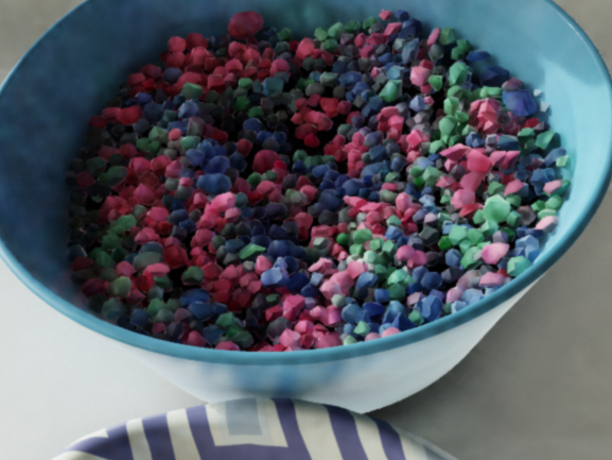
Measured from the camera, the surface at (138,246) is 30.3 cm away.
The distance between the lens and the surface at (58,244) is 29.4 cm.
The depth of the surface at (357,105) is 33.5 cm.
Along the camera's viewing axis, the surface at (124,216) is 30.3 cm out.
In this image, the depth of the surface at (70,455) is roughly 24.5 cm.
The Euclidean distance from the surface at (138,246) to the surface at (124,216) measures 1.0 cm.
